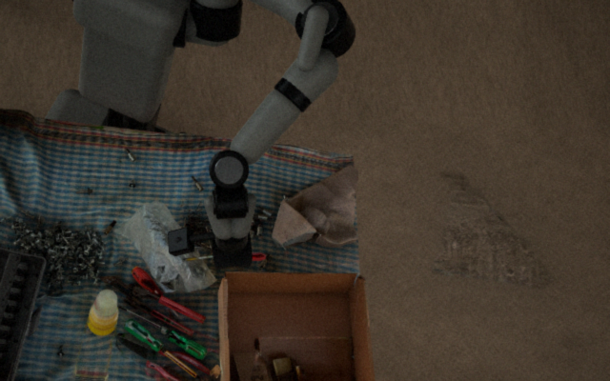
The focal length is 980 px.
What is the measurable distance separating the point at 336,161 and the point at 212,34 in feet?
1.500

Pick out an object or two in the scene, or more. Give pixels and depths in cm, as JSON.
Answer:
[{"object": "brass padlock", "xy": [283, 367], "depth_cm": 182.9}, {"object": "beige towel", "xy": [315, 221], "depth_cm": 196.3}, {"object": "screwdriver", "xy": [137, 329], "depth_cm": 178.0}]

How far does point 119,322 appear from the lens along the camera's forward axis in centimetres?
180.8

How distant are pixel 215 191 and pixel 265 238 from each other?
1.214ft

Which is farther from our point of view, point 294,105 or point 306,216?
point 306,216

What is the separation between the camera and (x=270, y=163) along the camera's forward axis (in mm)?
2039

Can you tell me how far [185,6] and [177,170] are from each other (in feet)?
1.223

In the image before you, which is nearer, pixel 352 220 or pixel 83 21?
pixel 83 21

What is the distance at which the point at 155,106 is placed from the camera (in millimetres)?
2029

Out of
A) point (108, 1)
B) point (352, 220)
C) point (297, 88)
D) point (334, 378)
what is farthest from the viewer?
point (352, 220)

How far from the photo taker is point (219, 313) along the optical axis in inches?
72.33

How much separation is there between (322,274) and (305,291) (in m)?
0.081

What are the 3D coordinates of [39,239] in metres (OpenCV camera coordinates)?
(-0.491, 0.091, 1.812)

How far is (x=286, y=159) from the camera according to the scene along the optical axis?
80.90 inches

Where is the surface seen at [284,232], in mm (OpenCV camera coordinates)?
(-41, 84, 1935)

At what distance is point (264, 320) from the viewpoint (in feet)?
6.157

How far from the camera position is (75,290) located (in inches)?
71.36

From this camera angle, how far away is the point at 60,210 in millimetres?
1876
